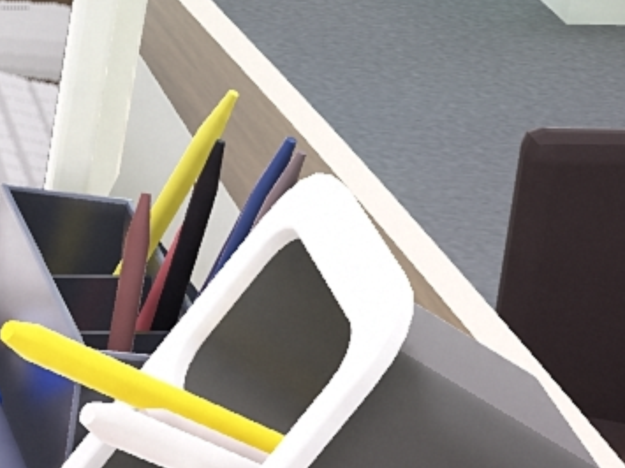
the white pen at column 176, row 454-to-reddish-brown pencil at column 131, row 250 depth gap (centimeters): 12.9
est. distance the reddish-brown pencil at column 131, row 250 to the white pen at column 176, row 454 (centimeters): 14.0
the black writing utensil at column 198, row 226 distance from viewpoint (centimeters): 85.8
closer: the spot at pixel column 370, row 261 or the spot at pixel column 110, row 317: spot at pixel column 370, row 261
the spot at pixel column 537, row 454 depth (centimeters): 75.8
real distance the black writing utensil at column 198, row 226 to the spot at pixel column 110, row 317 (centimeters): 6.5
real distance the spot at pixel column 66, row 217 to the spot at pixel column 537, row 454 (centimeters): 23.3
